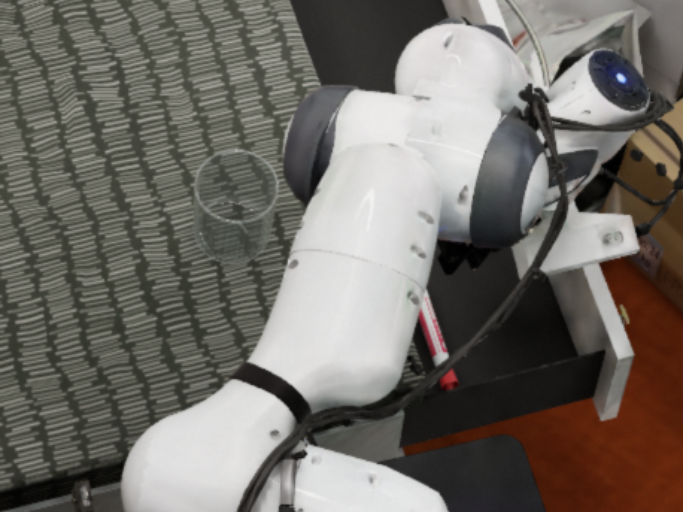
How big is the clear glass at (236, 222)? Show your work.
True size: about 11.5 cm
Edge pixels: (236, 149), (236, 264)
Size in the image = 264 - 149 = 115 px
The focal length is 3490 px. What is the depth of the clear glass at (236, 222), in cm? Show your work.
Depth = focal length * true size / size in the image = 3490 * 11.5 / 115 = 349.0 cm
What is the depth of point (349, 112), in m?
2.811
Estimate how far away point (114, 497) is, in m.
3.344
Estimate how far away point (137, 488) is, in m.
2.637
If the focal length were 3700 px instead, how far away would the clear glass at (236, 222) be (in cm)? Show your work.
Depth = focal length * true size / size in the image = 3700 * 11.5 / 115 = 370.0 cm
